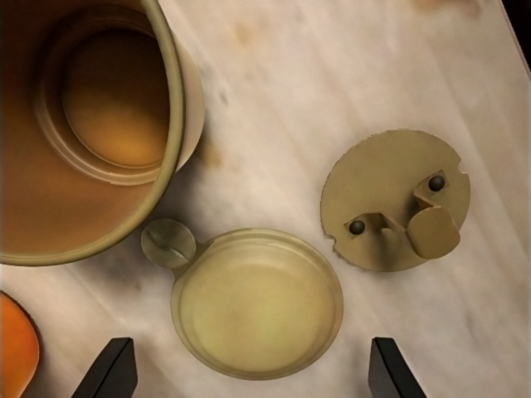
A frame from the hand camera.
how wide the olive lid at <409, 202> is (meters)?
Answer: 0.058 m
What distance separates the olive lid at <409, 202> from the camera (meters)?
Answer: 0.122 m
